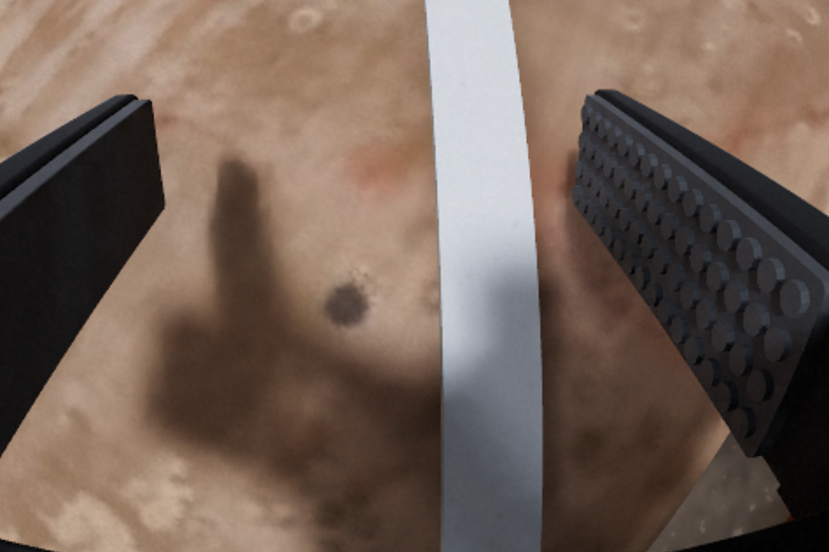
Compute the x-y correction (tool frame, no approach) needed to point the gripper at the narrow white offcut strip at (487,88). Answer in inches. Use a full sentence.
=> Lining up the fingers on the narrow white offcut strip at (487,88) means moving them 1.1 inches right and 0.1 inches up.
quick check: point (483,39) left or right of the tool tip
Tell me briefly.
=> Point (483,39) is positioned to the gripper's right.
How much approach distance remains between the fingertips and the narrow white offcut strip at (487,88)? Answer in inches. Use a full sentence.
=> For the fingertips to be even with the narrow white offcut strip at (487,88), the arm must advance 1.1 inches.
How much do I need to move up or down, in my own frame, to center the gripper on point (483,39)? Answer in inches. Use a full sentence.
=> The up/down move of the end effector in its own frame that lines it up with point (483,39) is 0.5 inches up.
